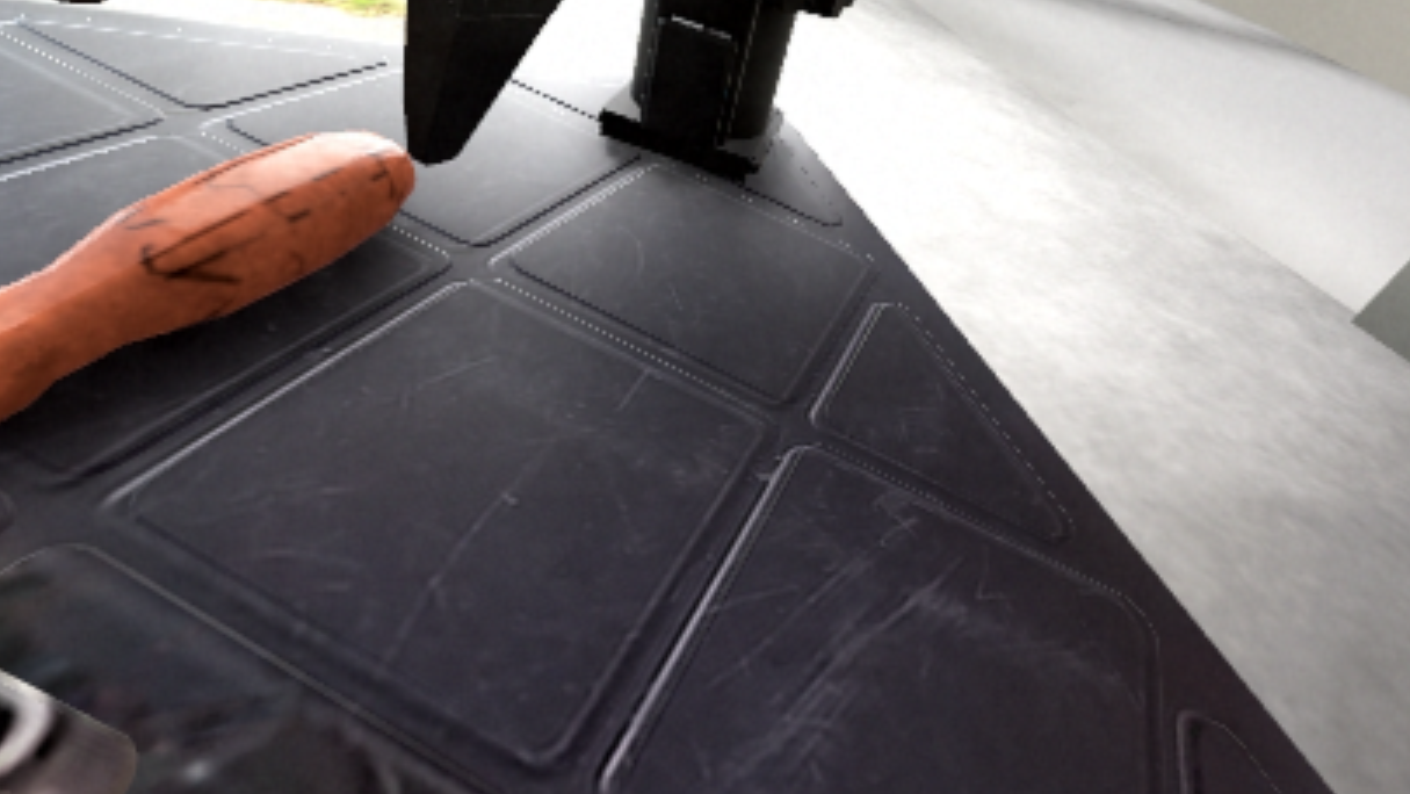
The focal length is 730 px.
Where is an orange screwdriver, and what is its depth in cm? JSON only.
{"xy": [186, 245], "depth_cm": 15.1}
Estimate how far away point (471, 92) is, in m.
0.143
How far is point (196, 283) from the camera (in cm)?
15.2
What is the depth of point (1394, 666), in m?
1.112
